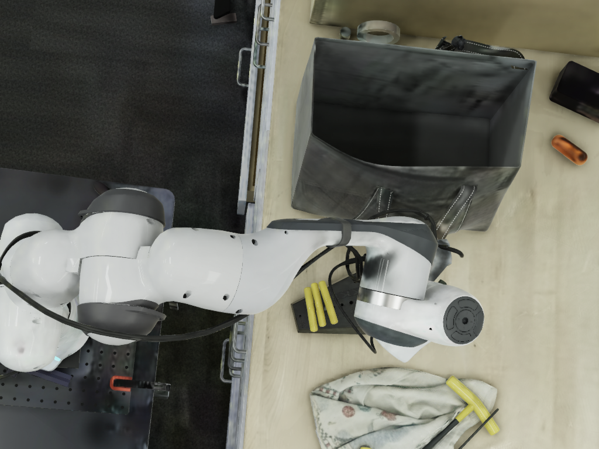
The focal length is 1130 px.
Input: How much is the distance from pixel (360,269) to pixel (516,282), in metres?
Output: 0.60 m.
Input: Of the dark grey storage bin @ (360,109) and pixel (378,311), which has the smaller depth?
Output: Pixel (378,311).
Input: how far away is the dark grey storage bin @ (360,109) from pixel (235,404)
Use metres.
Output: 0.85 m.
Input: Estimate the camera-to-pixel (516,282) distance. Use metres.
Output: 2.17 m.
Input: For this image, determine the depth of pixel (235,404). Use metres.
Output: 2.69 m.
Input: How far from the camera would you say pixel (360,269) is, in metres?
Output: 1.67 m.
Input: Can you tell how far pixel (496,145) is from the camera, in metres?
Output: 2.16 m.
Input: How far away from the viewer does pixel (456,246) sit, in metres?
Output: 2.18 m.
